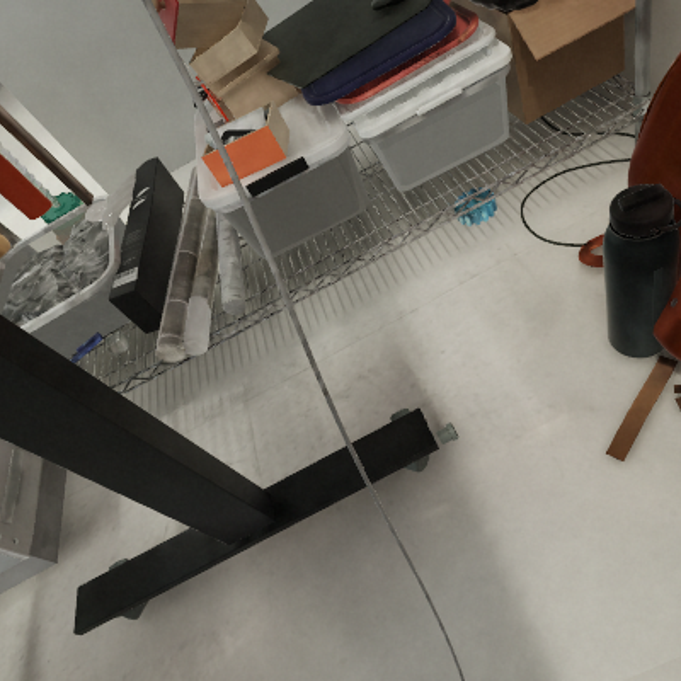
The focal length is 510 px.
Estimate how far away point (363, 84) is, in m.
0.866
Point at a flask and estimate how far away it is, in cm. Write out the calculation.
Location: (639, 217)
Edges: (602, 262), (677, 276)
Apparent size = sqrt((677 - 602)^2 + (276 - 262)^2) = 76 px
True size: about 9.5 cm
Depth = focal length * true size / apparent size = 510 * 9.5 / 76 = 63.8 cm
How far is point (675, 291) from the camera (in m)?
0.687
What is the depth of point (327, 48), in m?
0.974
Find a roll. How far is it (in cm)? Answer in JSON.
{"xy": [191, 239], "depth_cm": 111.8}
